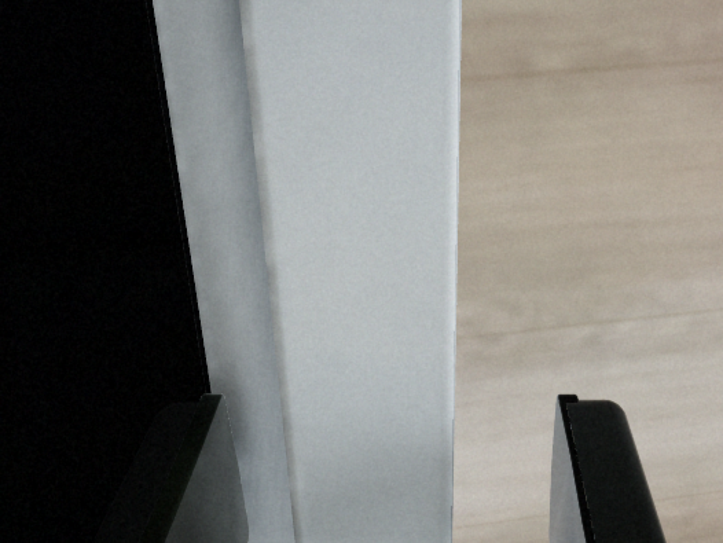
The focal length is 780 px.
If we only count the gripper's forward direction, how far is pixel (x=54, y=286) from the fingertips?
0.156 metres.
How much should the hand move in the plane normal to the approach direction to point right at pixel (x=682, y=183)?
0.160 metres right, then 0.124 metres down.
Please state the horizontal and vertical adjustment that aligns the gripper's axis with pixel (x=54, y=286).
0.122 metres left, then 0.065 metres down.
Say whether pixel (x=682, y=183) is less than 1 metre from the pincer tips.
Yep.
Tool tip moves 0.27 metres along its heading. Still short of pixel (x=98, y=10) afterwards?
Nope.
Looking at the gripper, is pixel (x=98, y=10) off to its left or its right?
Left.
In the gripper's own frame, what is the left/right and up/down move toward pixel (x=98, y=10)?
0.105 metres left, then 0.017 metres up.
